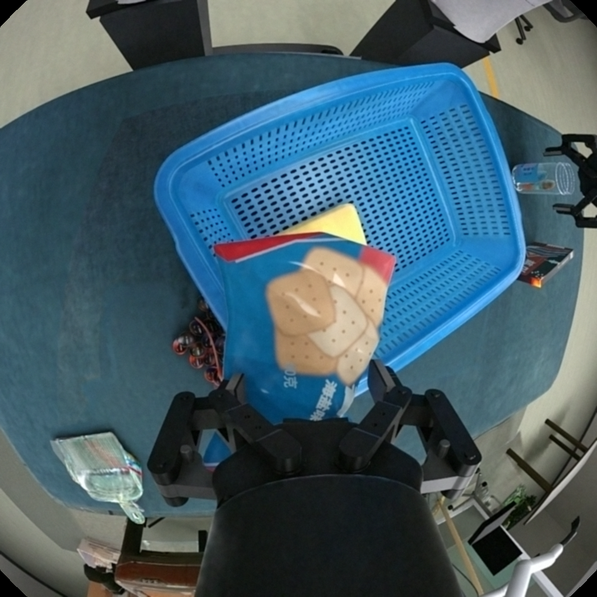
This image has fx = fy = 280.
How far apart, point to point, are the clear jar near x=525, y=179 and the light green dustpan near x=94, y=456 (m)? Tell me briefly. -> 0.822 m or so.
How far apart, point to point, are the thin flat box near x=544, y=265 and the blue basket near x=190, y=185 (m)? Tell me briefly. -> 0.497 m or so.
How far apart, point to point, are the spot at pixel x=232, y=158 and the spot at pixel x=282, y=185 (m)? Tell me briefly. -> 0.083 m or so.
